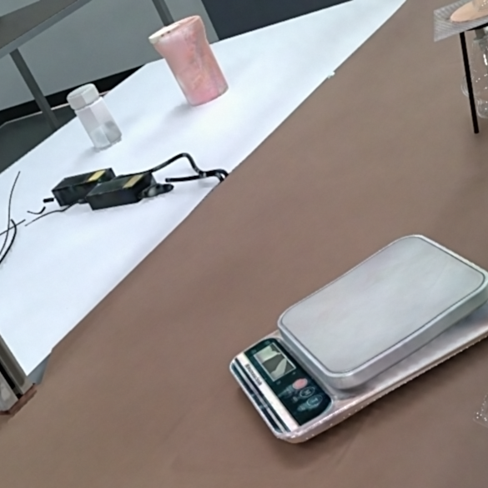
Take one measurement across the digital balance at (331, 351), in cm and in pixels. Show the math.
True size ≈ 20.0 cm
Opposite edges: (250, 399), (478, 266)
Size in pixels = √((478 − 250)² + (399 − 266)²) = 264 px
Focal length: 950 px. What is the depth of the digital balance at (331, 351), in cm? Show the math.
Depth = focal length × true size ÷ size in pixels = 950 × 20.0 ÷ 264 = 72.0 cm
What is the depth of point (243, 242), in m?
1.059
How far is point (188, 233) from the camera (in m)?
1.153
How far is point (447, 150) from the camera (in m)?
1.036
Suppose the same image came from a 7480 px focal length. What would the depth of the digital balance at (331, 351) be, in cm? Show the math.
Depth = focal length × true size ÷ size in pixels = 7480 × 20.0 ÷ 264 = 566.7 cm
